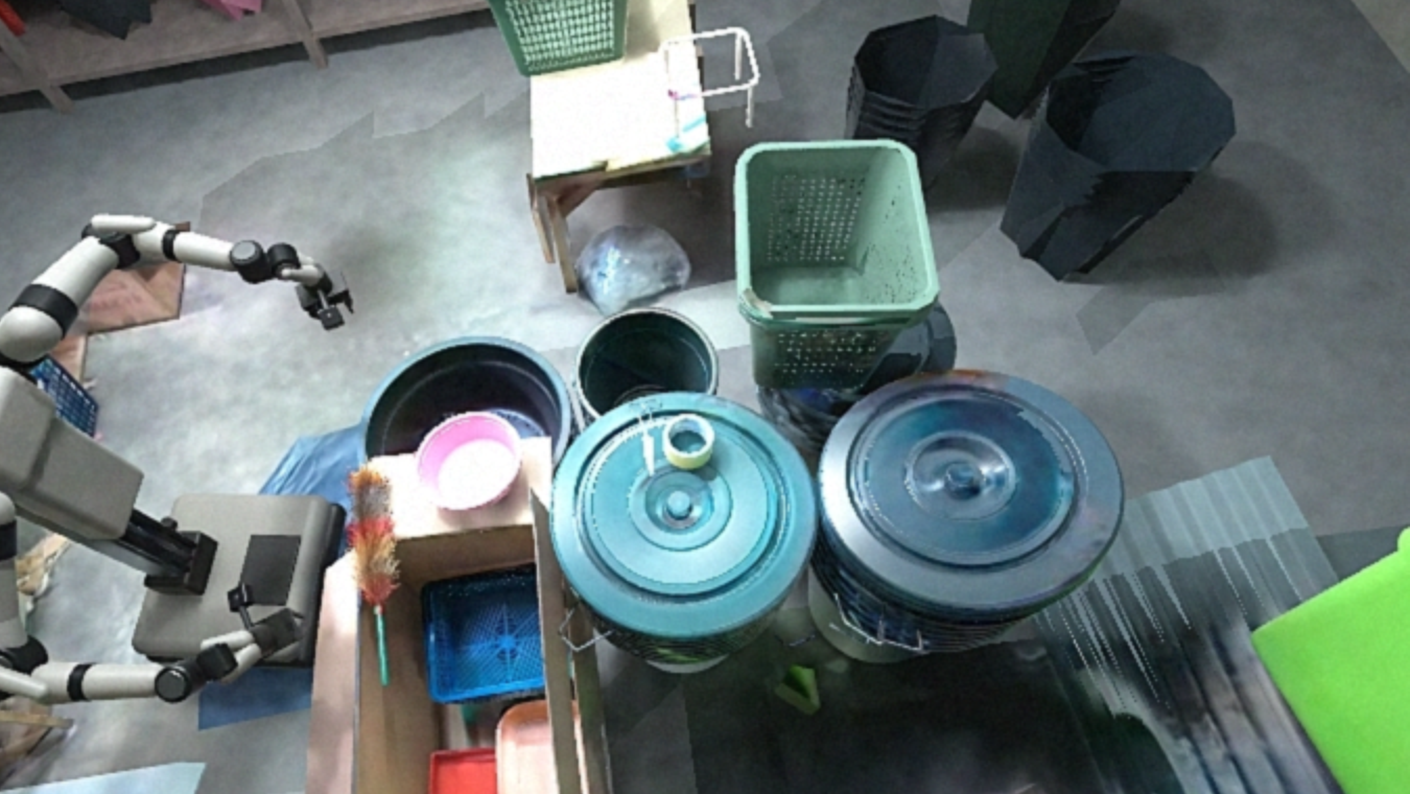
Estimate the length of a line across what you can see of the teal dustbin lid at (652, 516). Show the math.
Real span ≈ 50.4 cm
Edge pixels: (549, 516), (818, 516)
Span in pixels = 818 - 549 = 269 px
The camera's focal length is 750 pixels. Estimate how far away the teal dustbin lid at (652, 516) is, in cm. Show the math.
Distance = focal length · real span / span in pixels = 750 · 50.4 / 269 = 140.5 cm
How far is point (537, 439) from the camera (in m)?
1.745
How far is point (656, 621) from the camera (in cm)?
132.3
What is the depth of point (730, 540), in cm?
137.3
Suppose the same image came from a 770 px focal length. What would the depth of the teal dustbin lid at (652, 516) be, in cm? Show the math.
Distance = focal length · real span / span in pixels = 770 · 50.4 / 269 = 144.3 cm
